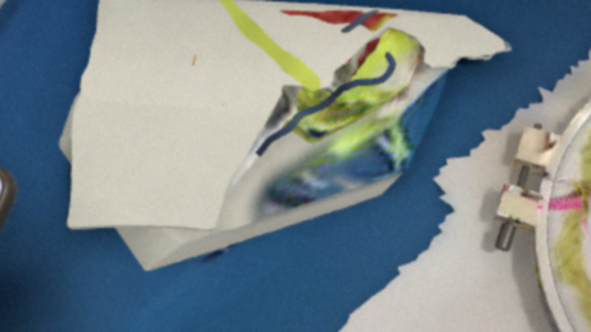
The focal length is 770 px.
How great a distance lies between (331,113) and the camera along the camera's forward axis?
300 mm

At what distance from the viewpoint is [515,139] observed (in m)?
0.300

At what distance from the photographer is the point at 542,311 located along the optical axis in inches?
11.07

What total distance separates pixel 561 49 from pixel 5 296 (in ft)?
0.781

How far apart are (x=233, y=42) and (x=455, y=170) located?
99 millimetres

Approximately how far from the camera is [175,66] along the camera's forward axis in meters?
0.301

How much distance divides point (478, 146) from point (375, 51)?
5.4 centimetres

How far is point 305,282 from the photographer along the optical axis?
0.966 ft

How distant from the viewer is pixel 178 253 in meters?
0.296

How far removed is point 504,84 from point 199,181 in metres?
0.124

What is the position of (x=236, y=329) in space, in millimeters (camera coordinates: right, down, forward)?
(-22, 62, 292)

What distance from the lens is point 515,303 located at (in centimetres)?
28.6

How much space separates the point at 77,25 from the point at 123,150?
0.064 meters

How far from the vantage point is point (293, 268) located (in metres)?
0.296

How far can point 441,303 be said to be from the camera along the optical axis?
0.289 m

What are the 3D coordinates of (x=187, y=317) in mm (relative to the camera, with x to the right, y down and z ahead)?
(-41, 58, 293)

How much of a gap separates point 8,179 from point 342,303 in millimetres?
130

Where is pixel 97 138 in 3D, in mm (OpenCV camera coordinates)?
(-77, -11, 296)
